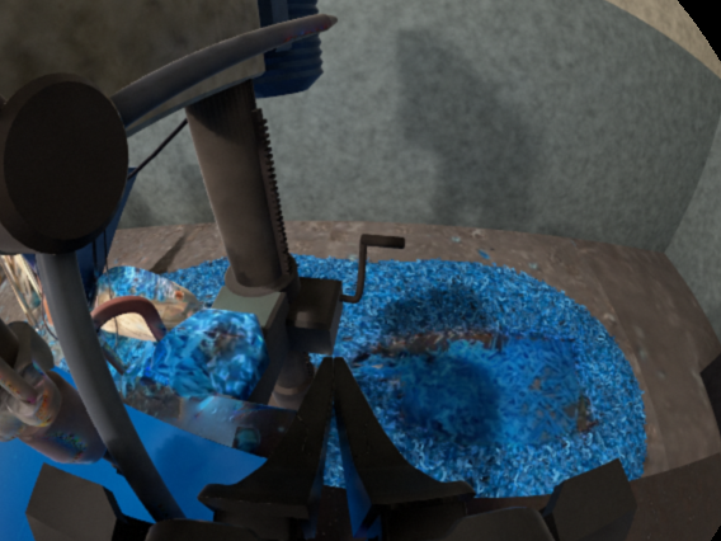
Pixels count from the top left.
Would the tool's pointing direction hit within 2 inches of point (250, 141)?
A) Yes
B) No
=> B
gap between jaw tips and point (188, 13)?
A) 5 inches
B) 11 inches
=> B
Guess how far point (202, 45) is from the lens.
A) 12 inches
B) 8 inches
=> B
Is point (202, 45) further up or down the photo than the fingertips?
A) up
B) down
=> A
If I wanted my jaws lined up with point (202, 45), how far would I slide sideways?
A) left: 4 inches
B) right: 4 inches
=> A
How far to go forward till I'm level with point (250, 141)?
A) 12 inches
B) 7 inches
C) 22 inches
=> A
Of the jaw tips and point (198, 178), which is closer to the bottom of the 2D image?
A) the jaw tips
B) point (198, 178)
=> A
